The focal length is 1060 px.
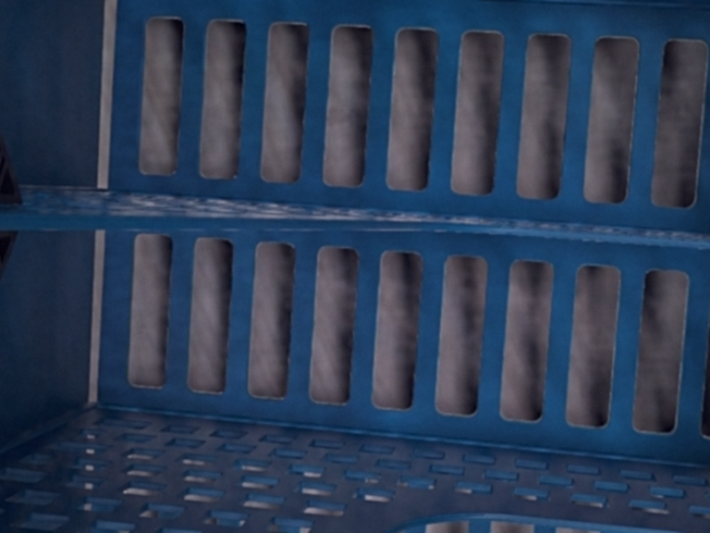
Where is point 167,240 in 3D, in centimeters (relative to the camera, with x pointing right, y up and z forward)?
(-7.6, 1.1, 43.1)

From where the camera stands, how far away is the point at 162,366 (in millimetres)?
435

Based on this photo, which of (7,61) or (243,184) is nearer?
(7,61)

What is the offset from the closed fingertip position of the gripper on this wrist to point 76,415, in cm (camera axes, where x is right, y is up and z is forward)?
(-3.2, -6.4, 21.0)

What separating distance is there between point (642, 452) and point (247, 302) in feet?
0.514

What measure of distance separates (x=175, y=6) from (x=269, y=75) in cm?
4.4

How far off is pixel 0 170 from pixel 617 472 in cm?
25.3

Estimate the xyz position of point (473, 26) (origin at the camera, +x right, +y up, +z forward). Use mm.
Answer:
(43, 87, 383)

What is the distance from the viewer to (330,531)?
0.280 m

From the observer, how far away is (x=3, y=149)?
0.173 meters

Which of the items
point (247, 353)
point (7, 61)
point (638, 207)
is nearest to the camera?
point (7, 61)

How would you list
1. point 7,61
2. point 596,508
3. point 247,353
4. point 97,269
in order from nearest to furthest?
1. point 596,508
2. point 7,61
3. point 247,353
4. point 97,269

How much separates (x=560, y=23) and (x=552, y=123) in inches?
1.60

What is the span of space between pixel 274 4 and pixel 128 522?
0.204 metres

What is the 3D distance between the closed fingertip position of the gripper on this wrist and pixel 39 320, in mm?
195

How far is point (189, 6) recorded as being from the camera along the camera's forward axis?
1.315 feet

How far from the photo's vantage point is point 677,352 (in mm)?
400

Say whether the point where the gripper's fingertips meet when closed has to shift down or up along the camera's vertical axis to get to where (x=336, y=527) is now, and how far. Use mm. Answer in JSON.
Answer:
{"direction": "down", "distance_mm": 79}

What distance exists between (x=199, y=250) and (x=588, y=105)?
0.535 ft

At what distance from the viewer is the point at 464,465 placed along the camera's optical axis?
0.357 meters

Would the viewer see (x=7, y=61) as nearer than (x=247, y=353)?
Yes

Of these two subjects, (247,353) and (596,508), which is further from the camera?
(247,353)

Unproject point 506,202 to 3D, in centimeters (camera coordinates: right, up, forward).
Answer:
(5.5, 2.3, 38.5)

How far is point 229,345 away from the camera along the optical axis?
0.405m

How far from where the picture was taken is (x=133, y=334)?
17.15 inches

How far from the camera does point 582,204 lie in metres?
0.380

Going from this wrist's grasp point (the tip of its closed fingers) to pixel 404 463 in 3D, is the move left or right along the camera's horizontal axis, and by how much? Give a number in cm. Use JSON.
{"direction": "right", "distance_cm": 8.7}
